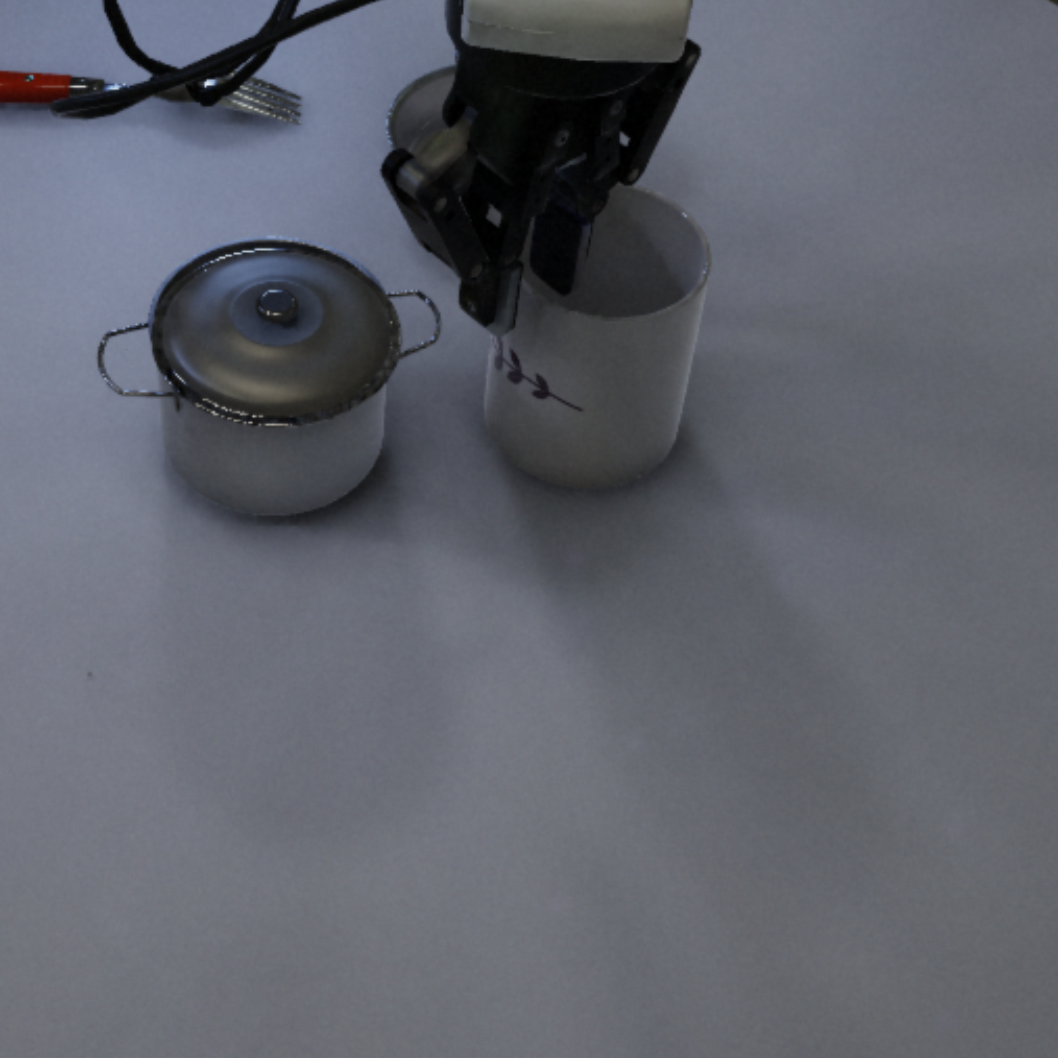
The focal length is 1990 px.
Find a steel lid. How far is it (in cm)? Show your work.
Position in the image: (295, 324)
Opposite edges: (150, 338), (402, 338)
Apparent size = 402 - 150 = 252 px
Physical size ≈ 9.6 cm
Depth = focal length · physical size / apparent size = 1990 · 9.6 / 252 = 75.8 cm
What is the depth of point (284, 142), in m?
0.944
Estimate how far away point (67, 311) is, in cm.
85.9
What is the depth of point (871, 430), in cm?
84.4
